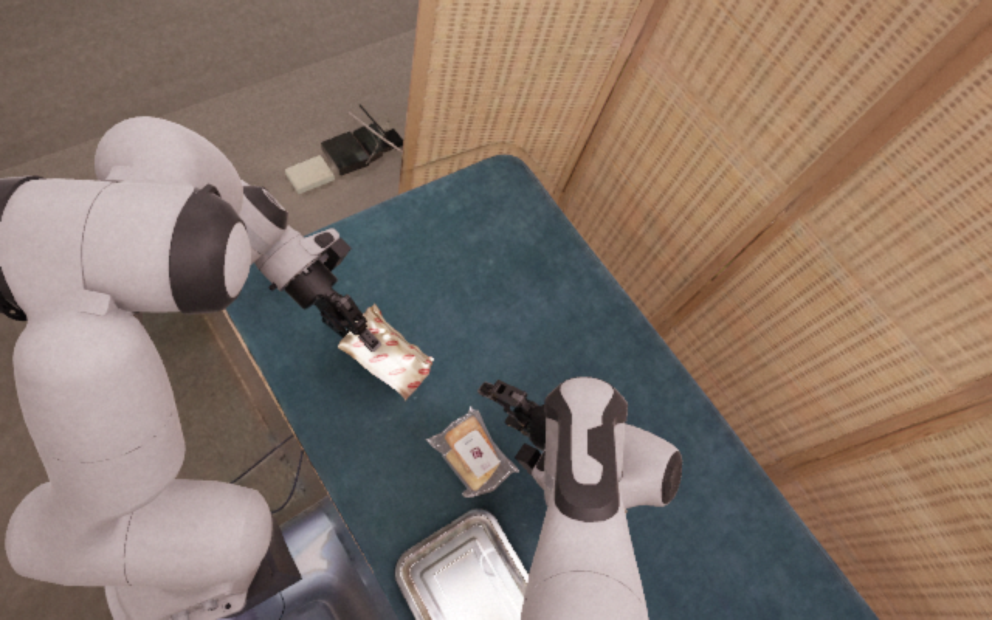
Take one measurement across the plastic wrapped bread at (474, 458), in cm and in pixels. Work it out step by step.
True size ≈ 13.6 cm
Edge pixels: (451, 423), (495, 489)
Size in pixels = √((495 - 451)² + (489 - 423)²) = 79 px
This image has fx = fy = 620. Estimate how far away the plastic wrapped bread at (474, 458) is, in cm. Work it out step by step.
Depth = focal length × true size / size in pixels = 620 × 13.6 / 79 = 106.7 cm
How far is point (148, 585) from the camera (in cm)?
64.6
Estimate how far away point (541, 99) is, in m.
1.48
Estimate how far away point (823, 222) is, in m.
1.23
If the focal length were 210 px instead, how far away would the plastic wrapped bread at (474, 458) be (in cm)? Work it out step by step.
Depth = focal length × true size / size in pixels = 210 × 13.6 / 79 = 36.2 cm
